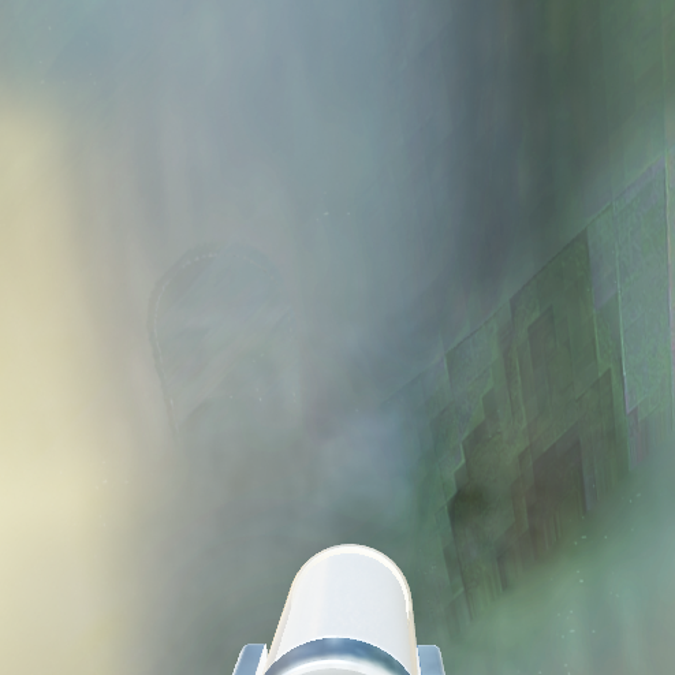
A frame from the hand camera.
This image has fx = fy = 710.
Query: The surface at (x=90, y=101) to the surface at (x=515, y=89), how far? [centimetres] Round it. Leave out the unit.
Result: 17
Query: Work out how far the surface at (x=515, y=89) is from the camera's viewpoint. [centimetres] Round it. Leave out the unit.
Result: 29
Query: At what distance from the camera does the surface at (x=662, y=432) appear? [centimetres] Round it. Leave out the unit.
Result: 29
Query: How far is the surface at (x=577, y=596) from the surface at (x=380, y=149)? [centimetres] Round it. Leave out the unit.
Result: 20
Query: Find the distance between the surface at (x=610, y=596) and the camera. [centimetres] Round it. Leave out the unit.
Result: 29
Query: Checking: how far is the surface at (x=610, y=126) from the surface at (x=662, y=432)? [centimetres] Round it. Leave out the unit.
Result: 13
Query: From this vantage point, how far off is the surface at (x=380, y=149)? [centimetres] Round it. Leave out the unit.
Result: 29
